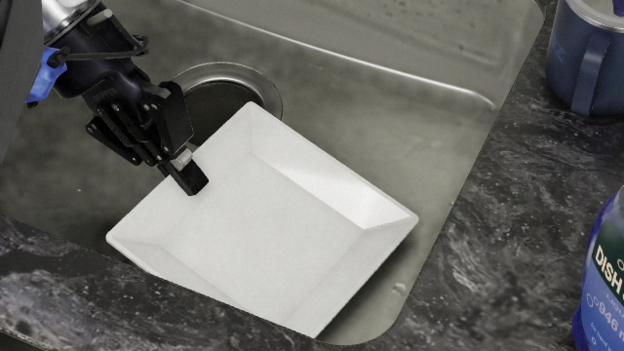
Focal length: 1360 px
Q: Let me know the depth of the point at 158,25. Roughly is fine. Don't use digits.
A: One hundred thirty-two centimetres.
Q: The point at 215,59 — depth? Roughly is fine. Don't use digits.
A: One hundred twenty-nine centimetres.
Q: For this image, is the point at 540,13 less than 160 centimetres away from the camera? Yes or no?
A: Yes.
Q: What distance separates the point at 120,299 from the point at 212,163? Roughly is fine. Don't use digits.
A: Twenty-three centimetres.
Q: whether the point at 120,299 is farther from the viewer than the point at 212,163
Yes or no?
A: No.
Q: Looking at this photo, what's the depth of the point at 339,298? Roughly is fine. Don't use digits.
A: One hundred ten centimetres.
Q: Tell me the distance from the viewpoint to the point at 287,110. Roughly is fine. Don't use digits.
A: One hundred twenty-five centimetres.
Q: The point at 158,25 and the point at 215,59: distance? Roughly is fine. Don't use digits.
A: Seven centimetres.
